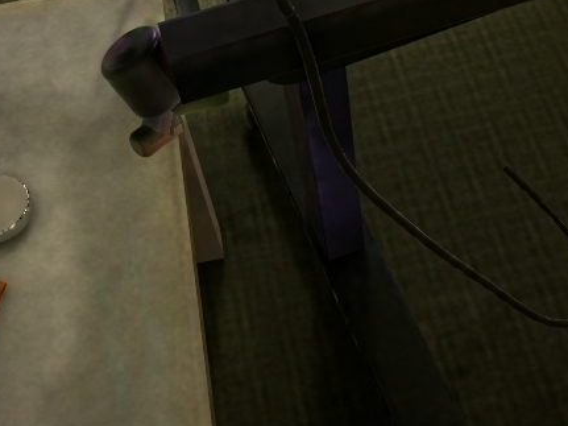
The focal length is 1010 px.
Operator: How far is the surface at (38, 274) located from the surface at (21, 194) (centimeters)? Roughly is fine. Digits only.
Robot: 8
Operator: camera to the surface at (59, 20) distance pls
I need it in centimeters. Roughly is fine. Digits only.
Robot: 101
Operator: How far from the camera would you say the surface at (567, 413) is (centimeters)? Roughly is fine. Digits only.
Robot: 118
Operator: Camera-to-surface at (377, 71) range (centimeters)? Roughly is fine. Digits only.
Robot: 151
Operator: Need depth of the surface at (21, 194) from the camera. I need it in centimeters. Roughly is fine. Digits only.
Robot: 87
